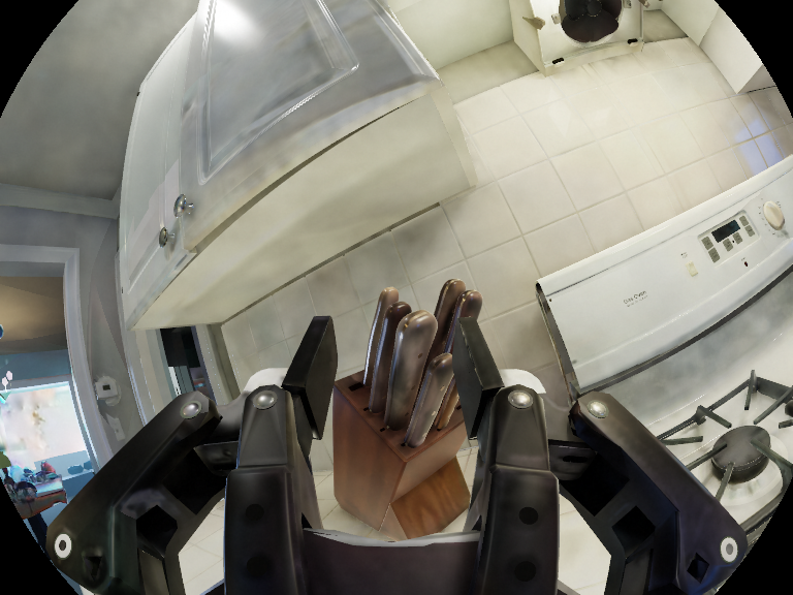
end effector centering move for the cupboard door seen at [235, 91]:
Left by 225 millimeters, up by 180 millimeters
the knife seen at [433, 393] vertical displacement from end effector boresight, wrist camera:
Down by 90 millimeters
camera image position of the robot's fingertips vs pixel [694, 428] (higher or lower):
Higher
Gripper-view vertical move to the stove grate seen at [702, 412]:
Down
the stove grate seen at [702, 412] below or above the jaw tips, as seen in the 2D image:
Below
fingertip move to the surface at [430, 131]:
Right by 39 millimeters, up by 93 millimeters, forward by 272 millimeters
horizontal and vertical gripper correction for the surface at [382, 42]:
Left by 15 millimeters, up by 196 millimeters
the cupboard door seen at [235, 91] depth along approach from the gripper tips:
317 millimeters
